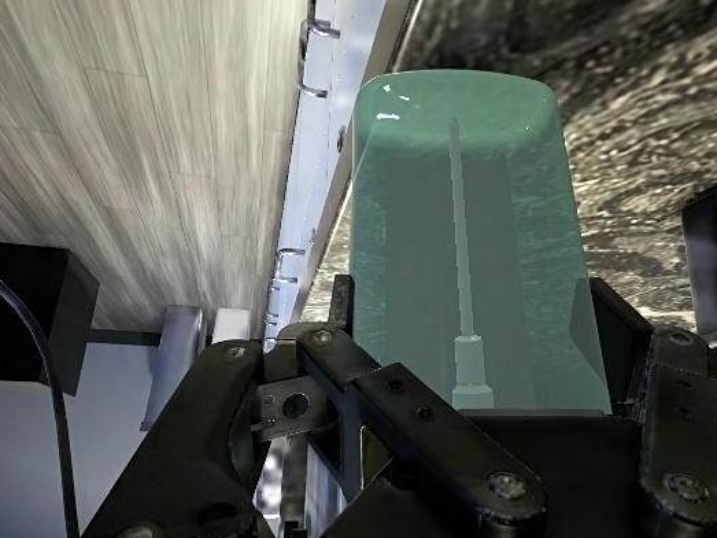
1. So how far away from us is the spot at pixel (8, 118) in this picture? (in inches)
59.7
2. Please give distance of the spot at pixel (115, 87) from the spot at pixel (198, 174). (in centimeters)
42.9
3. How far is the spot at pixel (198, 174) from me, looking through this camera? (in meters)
1.765
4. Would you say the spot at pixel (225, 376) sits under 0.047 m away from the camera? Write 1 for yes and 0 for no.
0
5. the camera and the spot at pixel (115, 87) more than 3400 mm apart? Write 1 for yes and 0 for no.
0
